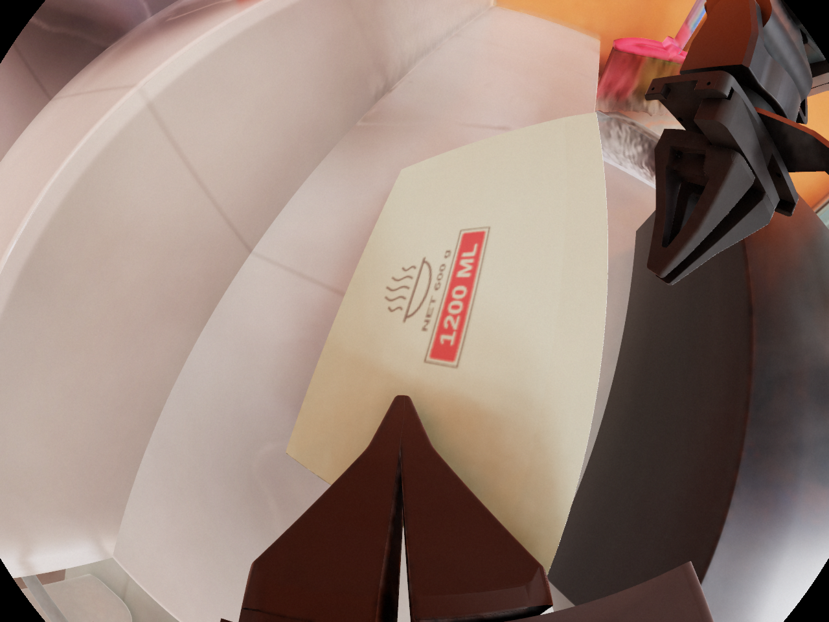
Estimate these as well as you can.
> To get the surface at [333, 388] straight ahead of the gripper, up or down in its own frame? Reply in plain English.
To aim directly at the surface at [333, 388], the end effector must shift, in its own frame, down.
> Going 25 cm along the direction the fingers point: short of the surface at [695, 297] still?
no
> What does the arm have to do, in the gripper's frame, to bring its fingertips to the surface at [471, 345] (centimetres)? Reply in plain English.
2.4 cm to the right, 1.7 cm up and 1.3 cm forward from the fingertips.
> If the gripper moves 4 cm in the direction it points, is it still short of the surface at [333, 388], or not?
no
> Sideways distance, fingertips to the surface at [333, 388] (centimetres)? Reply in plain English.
Looks like 3.1 cm to the left.
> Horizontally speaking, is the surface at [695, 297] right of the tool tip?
yes
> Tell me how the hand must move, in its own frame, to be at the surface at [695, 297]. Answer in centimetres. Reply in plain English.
The TCP reaches the surface at [695, 297] after a tool-frame translation of 26.8 cm to the right, 2.0 cm down and 12.6 cm forward.
